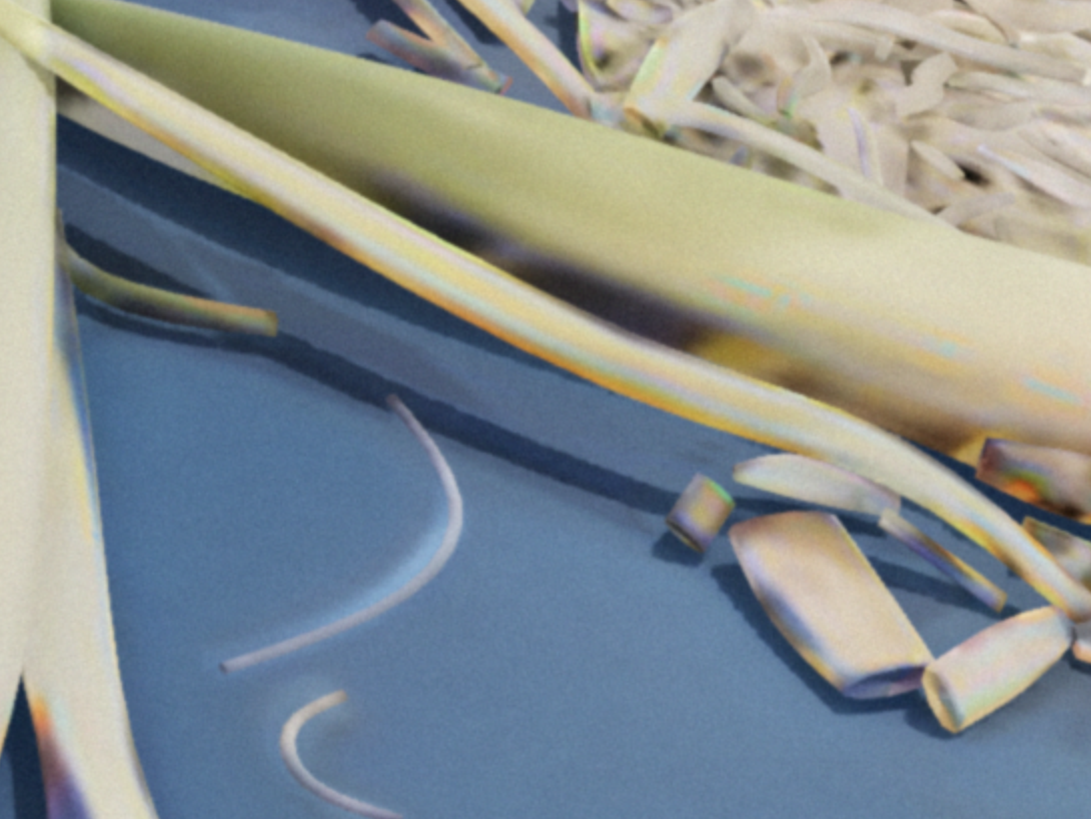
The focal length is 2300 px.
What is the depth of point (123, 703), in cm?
23.1
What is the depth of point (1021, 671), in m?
0.286
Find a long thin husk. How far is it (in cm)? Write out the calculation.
Location: (369, 245)
Edge pixels: (6, 42), (1068, 571)
Span in the image = sqrt((1068 - 6)**2 + (571 - 42)**2) = 1186 px
True span ~ 15.8 cm
Distance = focal length * true span / span in the image = 2300 * 15.8 / 1186 = 30.6 cm
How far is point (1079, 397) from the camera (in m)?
0.314
